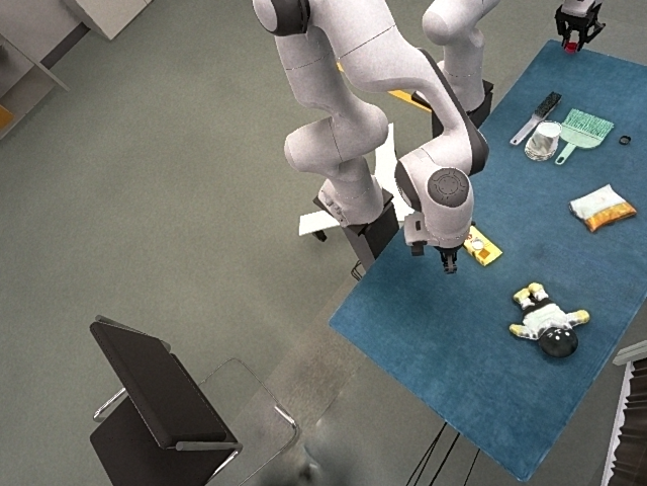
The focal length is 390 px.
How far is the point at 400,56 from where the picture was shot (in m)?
0.643

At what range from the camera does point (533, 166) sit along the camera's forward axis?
1.146m

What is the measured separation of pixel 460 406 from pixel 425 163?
616 mm

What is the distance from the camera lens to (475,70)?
3.737 feet

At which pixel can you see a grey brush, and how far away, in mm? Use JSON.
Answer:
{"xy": [546, 105], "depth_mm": 1176}

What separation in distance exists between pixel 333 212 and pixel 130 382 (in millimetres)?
747

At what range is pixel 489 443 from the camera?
2.989 ft

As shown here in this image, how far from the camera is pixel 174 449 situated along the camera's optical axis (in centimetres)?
135.2

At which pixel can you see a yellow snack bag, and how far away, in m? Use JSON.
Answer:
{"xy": [485, 258], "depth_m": 1.061}

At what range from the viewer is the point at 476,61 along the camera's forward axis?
1.110m

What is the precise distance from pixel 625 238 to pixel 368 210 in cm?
66.5

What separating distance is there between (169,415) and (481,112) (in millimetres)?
1326

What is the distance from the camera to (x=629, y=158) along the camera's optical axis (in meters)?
1.078

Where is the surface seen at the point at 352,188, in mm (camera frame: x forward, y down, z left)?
(1049, -145, -77)

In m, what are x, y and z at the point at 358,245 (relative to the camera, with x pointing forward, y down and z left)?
(1.420, 0.009, -0.127)

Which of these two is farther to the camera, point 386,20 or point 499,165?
point 499,165

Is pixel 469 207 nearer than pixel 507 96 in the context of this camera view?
Yes

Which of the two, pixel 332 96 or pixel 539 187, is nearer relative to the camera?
pixel 332 96

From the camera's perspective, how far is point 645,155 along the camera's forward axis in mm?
1070
